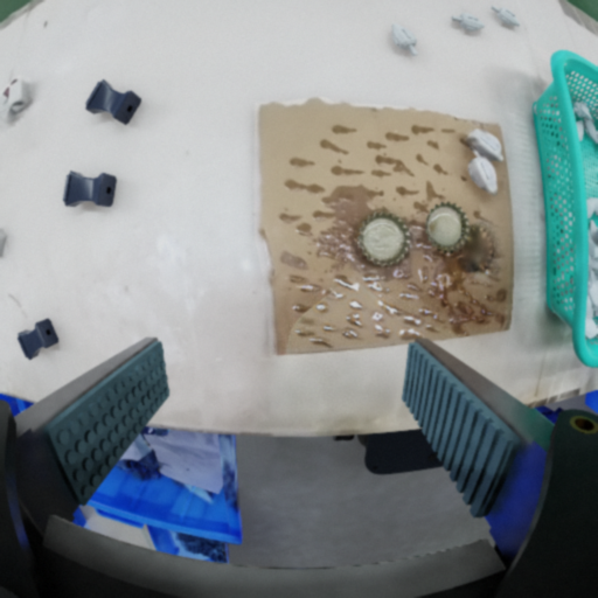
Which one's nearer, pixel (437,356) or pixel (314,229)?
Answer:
Closer: pixel (437,356)
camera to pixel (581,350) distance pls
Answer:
That's 13.1 cm.
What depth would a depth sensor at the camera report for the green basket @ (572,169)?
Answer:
It's roughly 11.5 cm from the lens.
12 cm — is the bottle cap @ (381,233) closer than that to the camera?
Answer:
no
